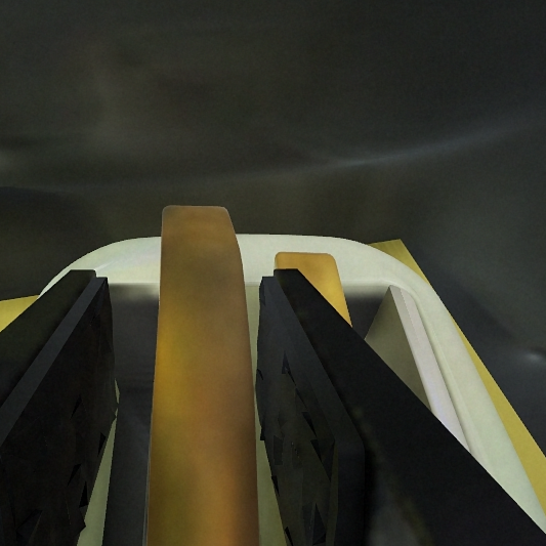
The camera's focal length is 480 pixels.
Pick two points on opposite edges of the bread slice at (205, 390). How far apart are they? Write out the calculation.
True span ≈ 1.5 cm
Edges: (153, 390), (254, 390)
Span in the image = 254 - 153 = 101 px
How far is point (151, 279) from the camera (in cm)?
14.9
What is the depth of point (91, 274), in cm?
7.3
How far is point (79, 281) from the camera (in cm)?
6.9
